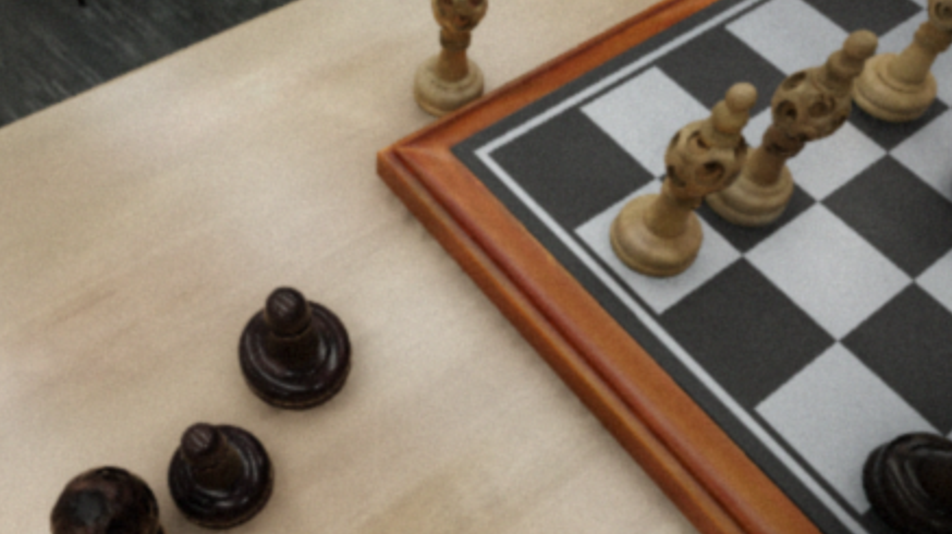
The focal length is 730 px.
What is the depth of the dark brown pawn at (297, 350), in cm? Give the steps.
True span ~ 3.7 cm
Opposite edges: (260, 398), (330, 309)
Span in the image = sqrt((330 - 260)**2 + (398 - 309)**2) = 113 px
Distance from the camera = focal length * true span / span in the image = 730 * 3.7 / 113 = 23.9 cm
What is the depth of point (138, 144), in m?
0.281
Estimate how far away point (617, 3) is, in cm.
32.7
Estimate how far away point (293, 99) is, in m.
0.294
